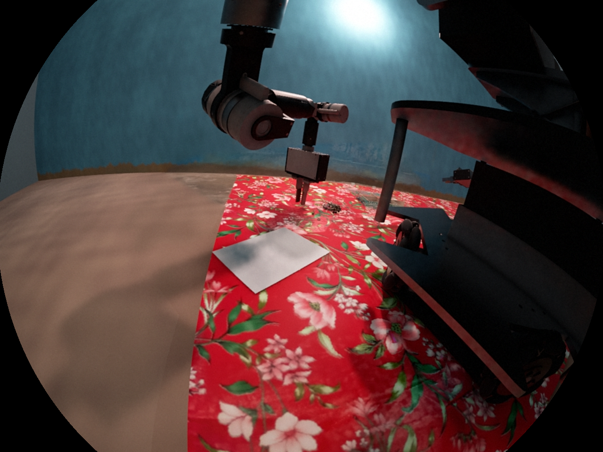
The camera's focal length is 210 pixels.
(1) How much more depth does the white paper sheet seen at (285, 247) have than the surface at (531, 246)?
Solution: 11.3 inches
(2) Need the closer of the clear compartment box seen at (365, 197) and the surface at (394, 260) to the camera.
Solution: The surface at (394, 260)
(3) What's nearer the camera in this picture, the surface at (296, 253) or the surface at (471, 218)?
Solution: The surface at (471, 218)
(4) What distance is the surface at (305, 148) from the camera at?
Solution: 23.9 inches
